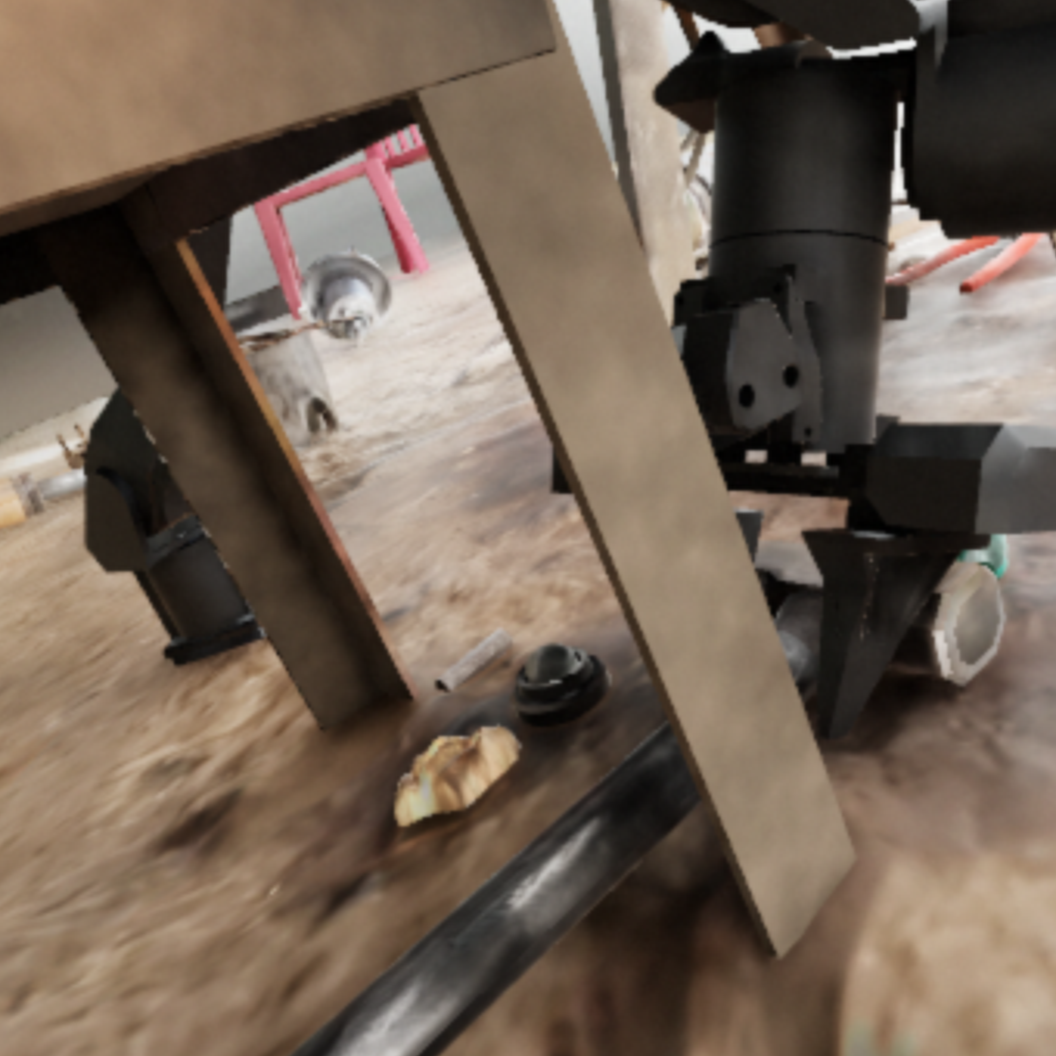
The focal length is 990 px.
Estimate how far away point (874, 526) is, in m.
0.29
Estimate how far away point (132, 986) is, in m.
0.34
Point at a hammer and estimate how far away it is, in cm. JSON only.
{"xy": [408, 1010], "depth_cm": 25.3}
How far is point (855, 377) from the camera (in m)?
0.30
